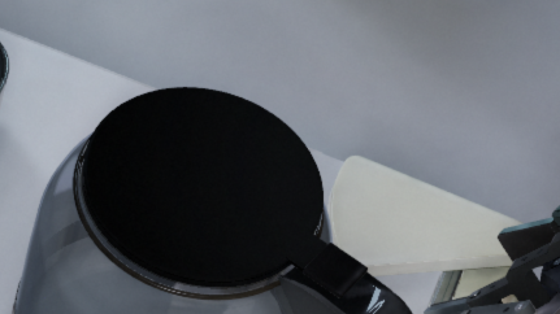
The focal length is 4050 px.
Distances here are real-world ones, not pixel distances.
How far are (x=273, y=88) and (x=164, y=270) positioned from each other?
481 mm

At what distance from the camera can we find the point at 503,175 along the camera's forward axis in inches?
92.90

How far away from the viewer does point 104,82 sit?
216.9 cm

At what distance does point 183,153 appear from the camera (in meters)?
1.938

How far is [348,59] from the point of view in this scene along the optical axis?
2.393 metres

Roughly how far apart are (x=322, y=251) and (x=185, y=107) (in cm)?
10.3

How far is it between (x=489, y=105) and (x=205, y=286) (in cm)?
52.3

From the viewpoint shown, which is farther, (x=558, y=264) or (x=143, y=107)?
(x=143, y=107)

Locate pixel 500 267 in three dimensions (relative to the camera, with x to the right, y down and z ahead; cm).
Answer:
(11.7, 5.9, 214.7)

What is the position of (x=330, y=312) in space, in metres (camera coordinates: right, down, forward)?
(0.024, 0.073, 1.909)

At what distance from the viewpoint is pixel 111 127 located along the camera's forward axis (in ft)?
6.366

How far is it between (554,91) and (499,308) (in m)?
0.623

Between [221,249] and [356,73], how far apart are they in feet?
1.623

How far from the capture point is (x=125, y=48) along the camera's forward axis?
2362 millimetres

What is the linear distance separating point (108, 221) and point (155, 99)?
0.267 ft

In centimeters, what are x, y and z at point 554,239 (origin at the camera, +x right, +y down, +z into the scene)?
(12.3, 3.7, 181.2)

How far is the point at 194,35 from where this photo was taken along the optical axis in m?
2.380

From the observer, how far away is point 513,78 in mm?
2410

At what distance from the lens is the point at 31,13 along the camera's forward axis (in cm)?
236.5
